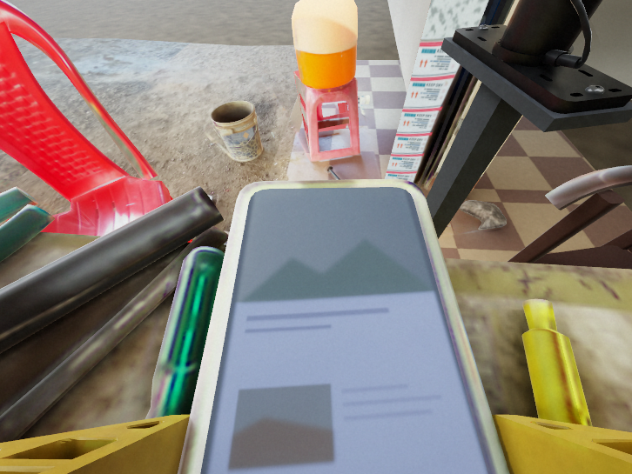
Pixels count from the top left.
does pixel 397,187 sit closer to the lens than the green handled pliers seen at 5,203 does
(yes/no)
Yes
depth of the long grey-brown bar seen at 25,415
9.0 cm
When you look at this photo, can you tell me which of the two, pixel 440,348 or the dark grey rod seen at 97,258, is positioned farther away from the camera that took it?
The dark grey rod seen at 97,258
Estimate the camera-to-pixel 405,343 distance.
6.8 cm
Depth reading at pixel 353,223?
9.1 cm
